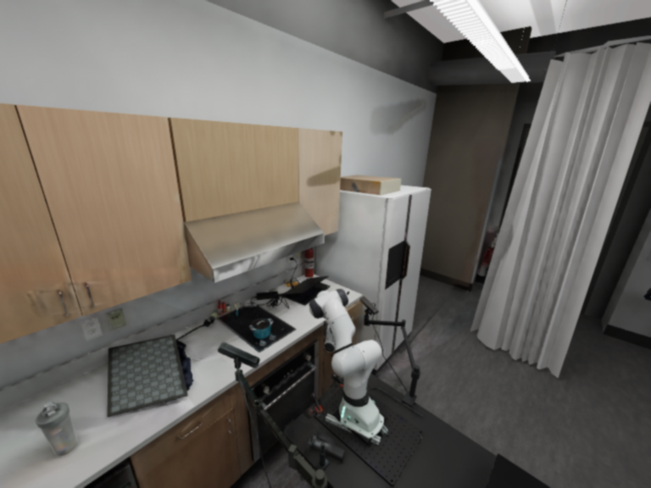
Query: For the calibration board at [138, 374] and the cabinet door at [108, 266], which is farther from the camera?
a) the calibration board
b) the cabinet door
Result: a
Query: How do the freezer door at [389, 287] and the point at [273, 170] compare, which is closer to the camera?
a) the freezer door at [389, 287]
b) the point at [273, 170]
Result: b
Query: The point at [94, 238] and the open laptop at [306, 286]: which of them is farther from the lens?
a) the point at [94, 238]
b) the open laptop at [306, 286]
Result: b
